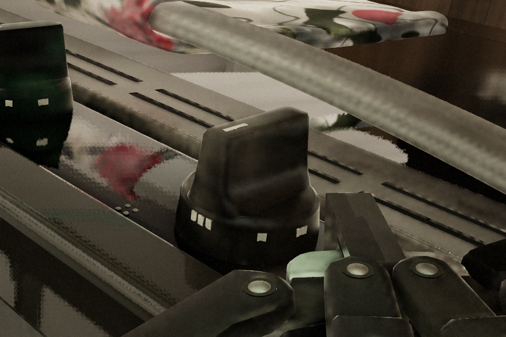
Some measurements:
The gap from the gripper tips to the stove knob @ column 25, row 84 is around 204mm.
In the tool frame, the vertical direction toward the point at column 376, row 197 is down.
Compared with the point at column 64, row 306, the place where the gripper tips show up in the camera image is higher.
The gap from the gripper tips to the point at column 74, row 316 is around 87mm.
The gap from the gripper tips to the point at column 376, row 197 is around 127mm.
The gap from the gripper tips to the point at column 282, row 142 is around 71mm.
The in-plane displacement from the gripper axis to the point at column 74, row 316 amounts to 75mm to the left and 38mm down.
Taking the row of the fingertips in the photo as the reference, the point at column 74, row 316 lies below it.
